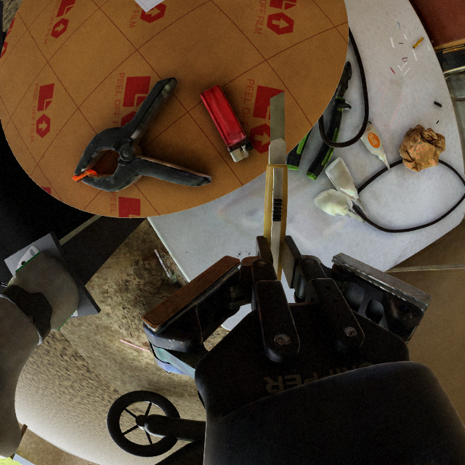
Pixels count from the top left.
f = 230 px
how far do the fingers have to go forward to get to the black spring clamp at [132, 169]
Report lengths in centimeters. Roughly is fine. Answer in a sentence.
The axial distance from the jaws to the black spring clamp at [132, 169] is 6cm.
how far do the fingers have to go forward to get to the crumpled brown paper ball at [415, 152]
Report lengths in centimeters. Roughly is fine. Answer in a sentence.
The axial distance from the jaws to the crumpled brown paper ball at [415, 152] is 12cm.
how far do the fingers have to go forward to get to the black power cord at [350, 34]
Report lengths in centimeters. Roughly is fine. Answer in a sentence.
The axial distance from the jaws to the black power cord at [350, 34] is 16cm.
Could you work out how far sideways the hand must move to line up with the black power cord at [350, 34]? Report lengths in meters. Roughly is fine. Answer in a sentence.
The side offset from the fingertips to the black power cord at [350, 34] works out to 0.14m right.
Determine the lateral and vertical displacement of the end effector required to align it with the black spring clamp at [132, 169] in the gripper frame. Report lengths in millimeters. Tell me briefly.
The gripper should go 127mm left and 52mm up.
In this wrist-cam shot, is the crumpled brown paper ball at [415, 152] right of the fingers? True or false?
true
